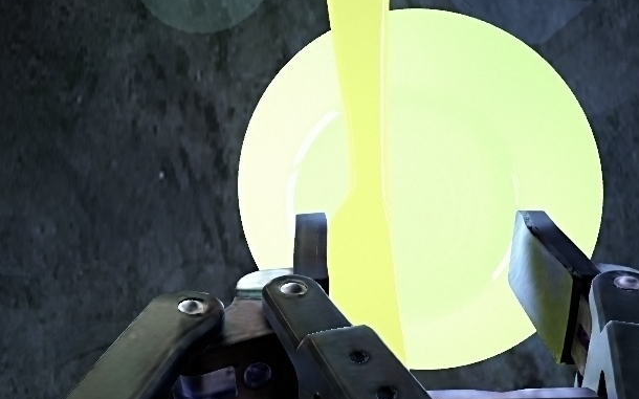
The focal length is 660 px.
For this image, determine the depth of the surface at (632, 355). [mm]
I'd say 95 millimetres.
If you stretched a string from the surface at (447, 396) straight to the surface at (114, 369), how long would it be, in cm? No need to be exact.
Just about 5 centimetres.
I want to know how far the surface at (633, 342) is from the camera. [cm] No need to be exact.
Roughly 10 centimetres from the viewpoint.
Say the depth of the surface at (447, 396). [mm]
98 millimetres.
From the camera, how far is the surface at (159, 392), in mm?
Close to 98 millimetres.
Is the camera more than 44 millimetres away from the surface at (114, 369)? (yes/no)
Yes
